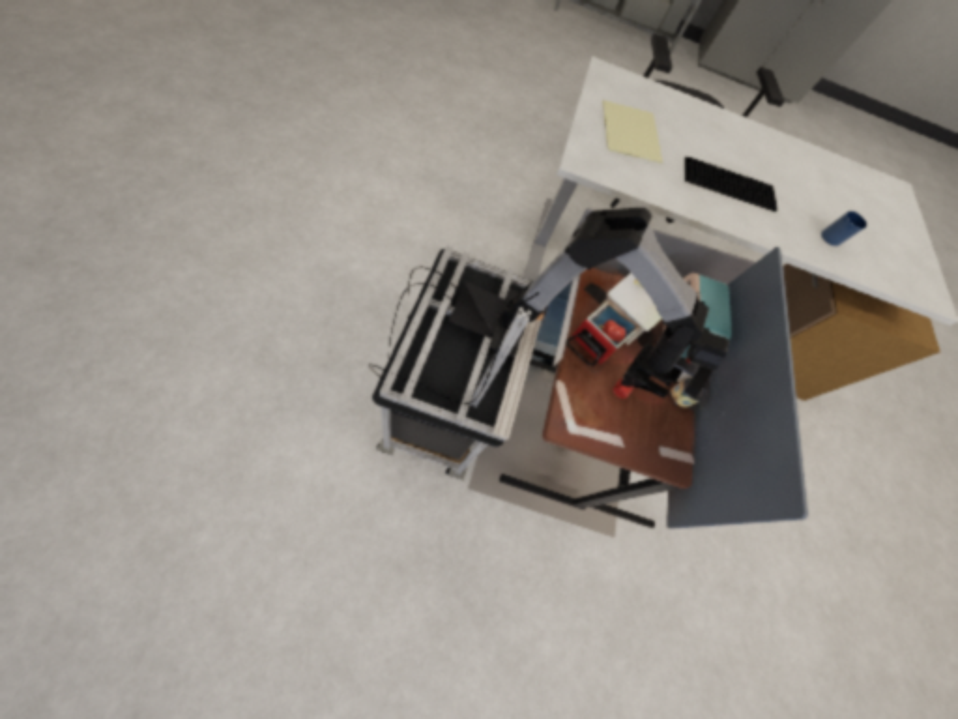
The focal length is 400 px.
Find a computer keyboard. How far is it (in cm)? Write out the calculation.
Location: (736, 190)
Opposite edges: (685, 168), (776, 199)
Size in the image = √((776 - 685)² + (199 - 168)²) = 96 px
Actual size ≈ 35.7 cm
Depth = focal length · actual size / size in the image = 400 · 35.7 / 96 = 148.8 cm
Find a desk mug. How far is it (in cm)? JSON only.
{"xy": [848, 221], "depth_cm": 135.4}
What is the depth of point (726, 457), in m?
0.932
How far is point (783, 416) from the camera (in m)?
0.820
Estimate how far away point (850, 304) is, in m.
1.547
